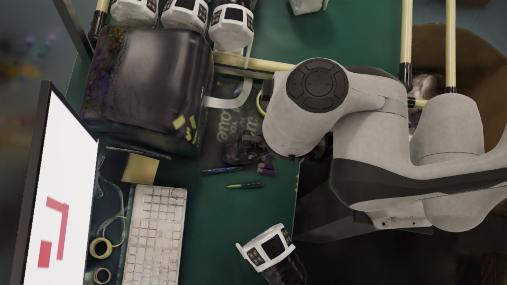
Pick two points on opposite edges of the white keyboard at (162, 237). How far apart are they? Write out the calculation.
Physical span: about 12.0 cm
Edge pixels: (129, 234), (182, 239)
Span in the image = sqrt((182 - 129)^2 + (239 - 234)^2) = 53 px
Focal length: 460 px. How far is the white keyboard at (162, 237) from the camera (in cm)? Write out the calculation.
Distance = focal length * physical span / span in the image = 460 * 12.0 / 53 = 104.2 cm
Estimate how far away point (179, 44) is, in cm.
101.3
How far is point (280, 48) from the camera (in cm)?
121.1
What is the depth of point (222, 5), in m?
1.059
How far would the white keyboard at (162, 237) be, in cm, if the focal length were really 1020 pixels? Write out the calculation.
Distance = focal length * physical span / span in the image = 1020 * 12.0 / 53 = 230.9 cm
